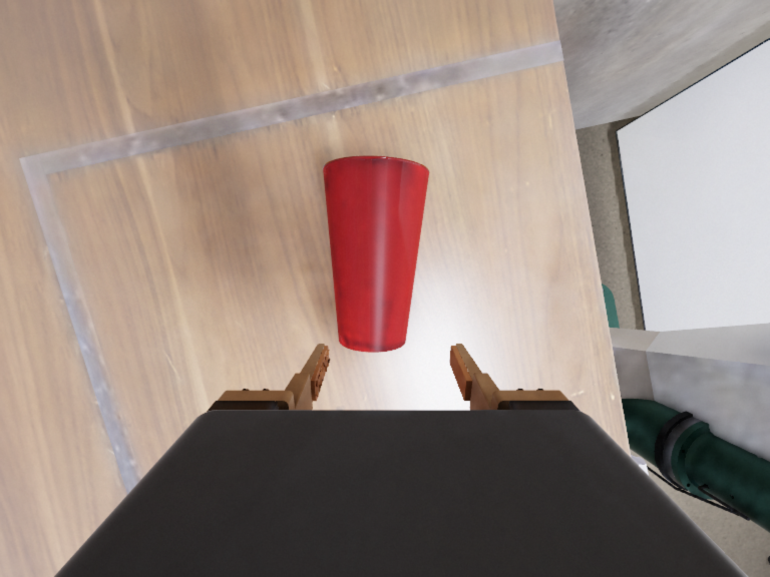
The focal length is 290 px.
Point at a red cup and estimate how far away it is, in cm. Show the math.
Location: (382, 260)
Edges: (376, 155), (376, 352)
Apparent span = 352 - 155 = 197 px
Actual span ≈ 13.5 cm
Depth = focal length · actual span / apparent span = 290 · 13.5 / 197 = 19.9 cm
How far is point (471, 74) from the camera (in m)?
0.26
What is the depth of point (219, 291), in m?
0.26
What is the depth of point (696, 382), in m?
0.48
